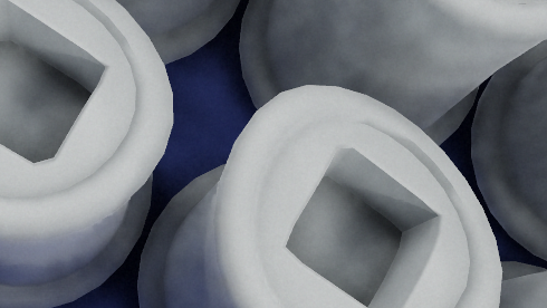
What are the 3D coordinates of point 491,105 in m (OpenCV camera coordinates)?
(0.057, -0.013, 0.379)

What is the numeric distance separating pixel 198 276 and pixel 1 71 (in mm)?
58

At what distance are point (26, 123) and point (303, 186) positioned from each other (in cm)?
5.9

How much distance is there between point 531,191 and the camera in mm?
366

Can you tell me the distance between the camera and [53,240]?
274mm

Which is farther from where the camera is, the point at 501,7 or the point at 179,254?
the point at 179,254

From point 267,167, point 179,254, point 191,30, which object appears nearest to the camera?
point 267,167

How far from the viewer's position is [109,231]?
328 millimetres

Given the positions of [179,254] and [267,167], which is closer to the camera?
[267,167]

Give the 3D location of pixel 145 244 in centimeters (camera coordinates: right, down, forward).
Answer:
(-3.2, 2.3, 36.0)

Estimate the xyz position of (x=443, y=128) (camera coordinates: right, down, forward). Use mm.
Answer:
(44, -7, 375)

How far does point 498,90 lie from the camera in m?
0.380

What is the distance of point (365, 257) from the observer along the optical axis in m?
0.282

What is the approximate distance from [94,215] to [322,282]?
41 mm

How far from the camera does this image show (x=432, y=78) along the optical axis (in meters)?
0.304

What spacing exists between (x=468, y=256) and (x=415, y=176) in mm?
18

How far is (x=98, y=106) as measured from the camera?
25.5 cm

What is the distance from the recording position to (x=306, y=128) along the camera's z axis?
0.254 meters

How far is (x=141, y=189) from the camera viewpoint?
359 millimetres

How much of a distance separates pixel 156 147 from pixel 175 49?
0.382 ft

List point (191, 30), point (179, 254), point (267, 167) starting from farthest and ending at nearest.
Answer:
point (191, 30) → point (179, 254) → point (267, 167)

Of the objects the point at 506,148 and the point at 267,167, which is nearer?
the point at 267,167

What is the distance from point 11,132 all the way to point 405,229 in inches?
3.13
